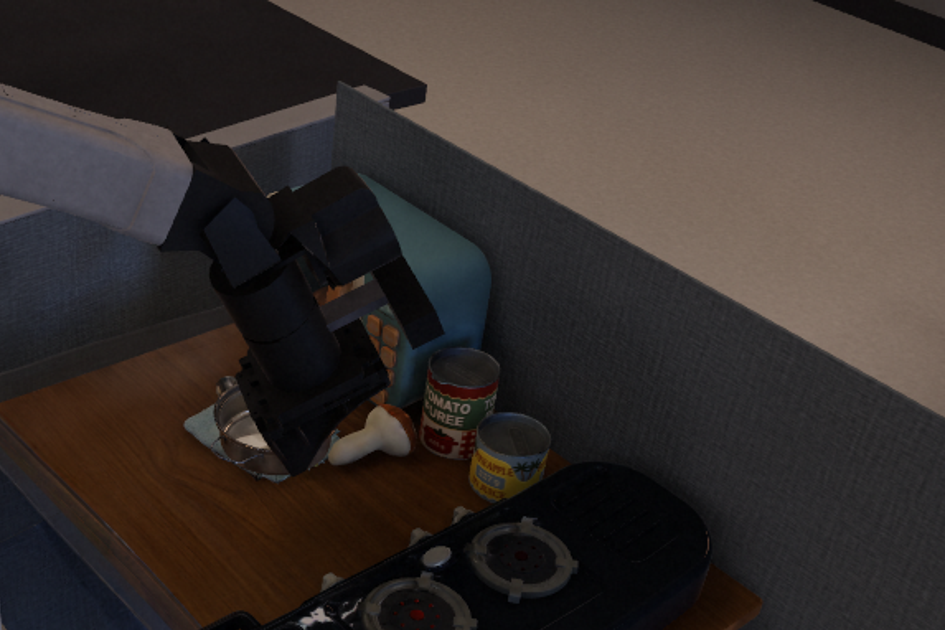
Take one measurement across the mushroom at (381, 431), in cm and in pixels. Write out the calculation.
True size ≈ 6.5 cm
Endpoints: (341, 437), (413, 427)
Apparent size = √((413 − 341)² + (437 − 427)²) = 73 px
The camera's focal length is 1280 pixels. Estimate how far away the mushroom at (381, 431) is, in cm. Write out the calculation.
Depth = focal length × true size / apparent size = 1280 × 6.5 / 73 = 114.0 cm
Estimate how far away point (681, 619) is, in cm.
104.0
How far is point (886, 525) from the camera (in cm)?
96.7
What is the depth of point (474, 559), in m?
1.00
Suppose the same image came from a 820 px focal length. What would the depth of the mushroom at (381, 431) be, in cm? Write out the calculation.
Depth = focal length × true size / apparent size = 820 × 6.5 / 73 = 73.0 cm
